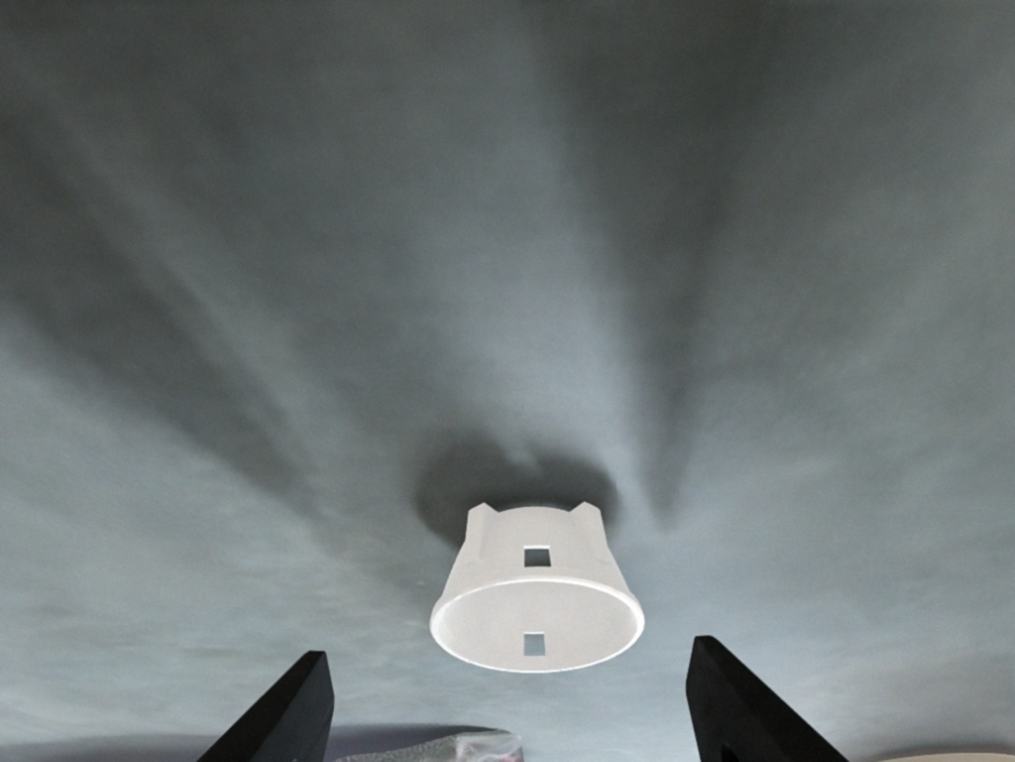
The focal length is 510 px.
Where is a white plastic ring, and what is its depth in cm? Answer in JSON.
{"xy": [583, 589], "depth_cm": 10.9}
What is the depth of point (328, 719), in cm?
9.0
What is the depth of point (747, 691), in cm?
7.1
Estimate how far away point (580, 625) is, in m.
0.107
